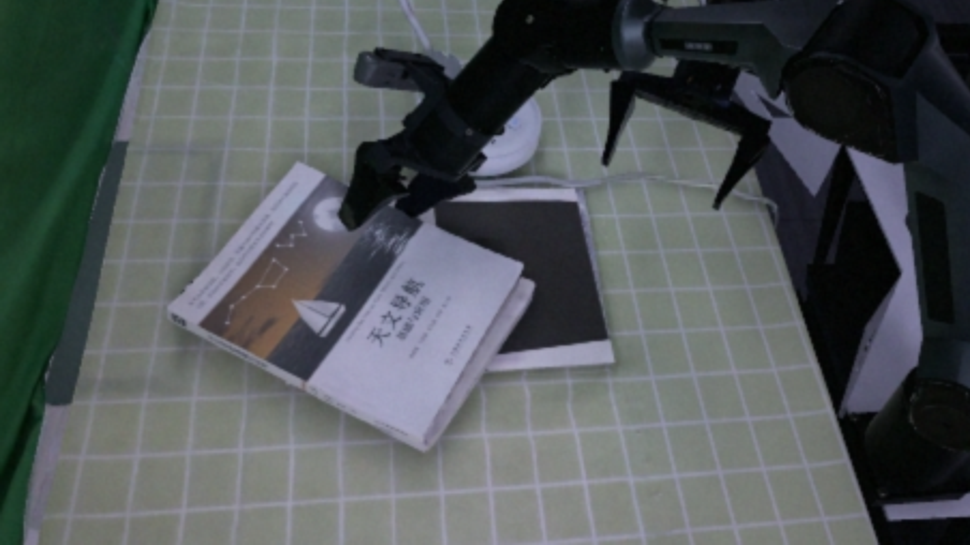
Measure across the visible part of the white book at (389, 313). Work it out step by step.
True size ≈ 24.3 cm
Edge pixels: (234, 233), (474, 358)
Size in the image = √((474 - 234)² + (358 - 233)²) = 271 px
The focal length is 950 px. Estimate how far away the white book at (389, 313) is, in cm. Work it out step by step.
Distance from the camera = focal length × true size / size in the image = 950 × 24.3 / 271 = 85.2 cm
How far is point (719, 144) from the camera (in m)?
1.07
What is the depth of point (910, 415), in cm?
72.2
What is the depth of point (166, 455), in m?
0.74
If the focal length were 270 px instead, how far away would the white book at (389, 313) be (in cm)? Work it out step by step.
Distance from the camera = focal length × true size / size in the image = 270 × 24.3 / 271 = 24.2 cm
